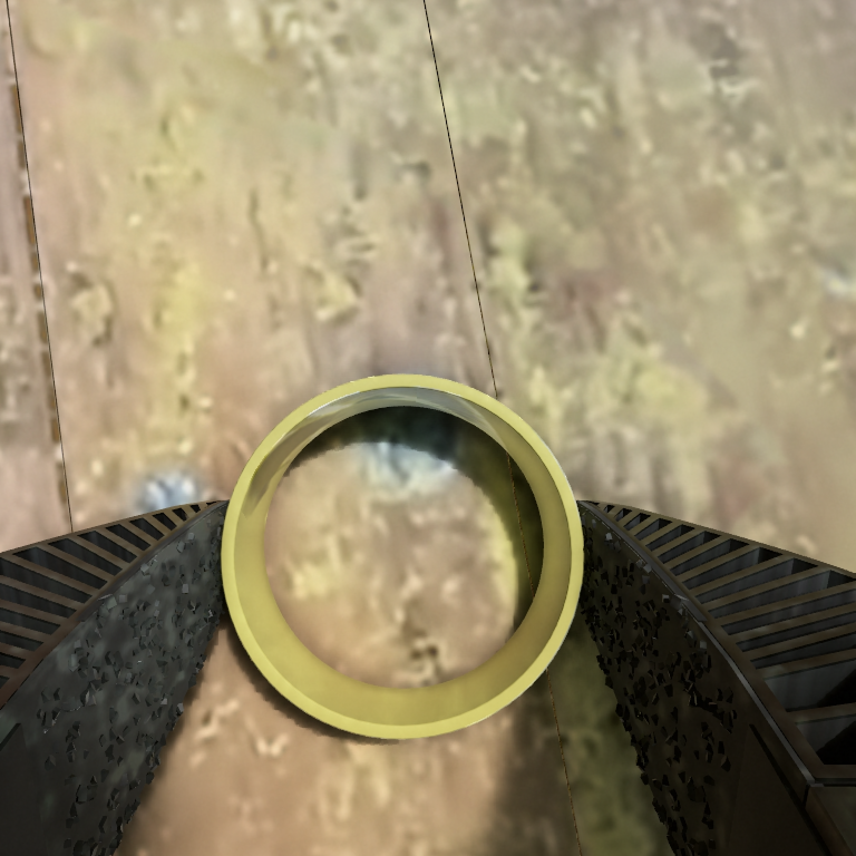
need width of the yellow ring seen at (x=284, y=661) 2.0 inches
